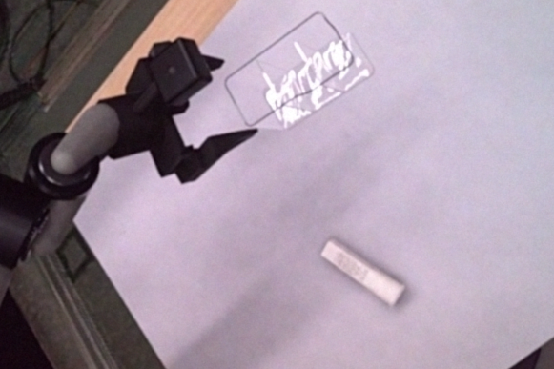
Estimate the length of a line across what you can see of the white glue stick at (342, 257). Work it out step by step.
Actual size ~ 6.0 cm
Edges: (326, 245), (373, 279)
Size in pixels = sqrt((373 - 326)**2 + (279 - 245)**2) = 58 px
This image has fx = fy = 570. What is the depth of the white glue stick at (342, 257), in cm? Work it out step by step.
Depth = focal length * actual size / size in pixels = 570 * 6.0 / 58 = 59.0 cm
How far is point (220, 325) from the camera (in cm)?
70.4
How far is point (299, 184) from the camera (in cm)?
66.6
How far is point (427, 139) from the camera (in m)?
0.597
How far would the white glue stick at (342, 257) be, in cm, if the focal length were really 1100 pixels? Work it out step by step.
Depth = focal length * actual size / size in pixels = 1100 * 6.0 / 58 = 113.8 cm
